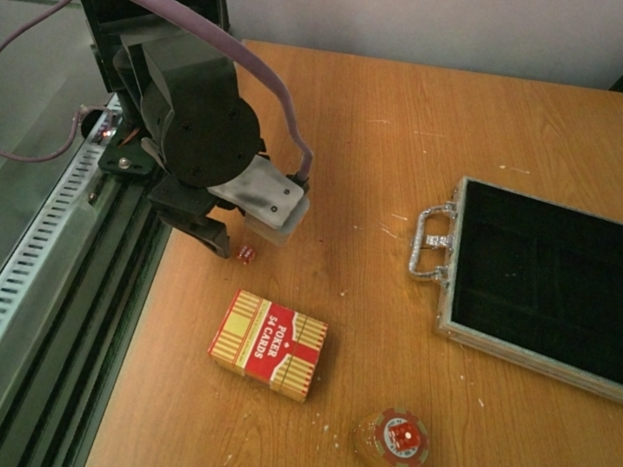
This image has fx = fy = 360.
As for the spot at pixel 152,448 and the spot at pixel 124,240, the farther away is the spot at pixel 124,240.
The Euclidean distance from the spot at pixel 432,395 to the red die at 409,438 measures 0.112 metres.
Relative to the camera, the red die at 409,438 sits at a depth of 0.260 metres.
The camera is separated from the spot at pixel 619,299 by 0.438 metres.
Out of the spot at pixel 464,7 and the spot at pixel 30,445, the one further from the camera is the spot at pixel 464,7.
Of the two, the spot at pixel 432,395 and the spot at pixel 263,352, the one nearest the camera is the spot at pixel 263,352.
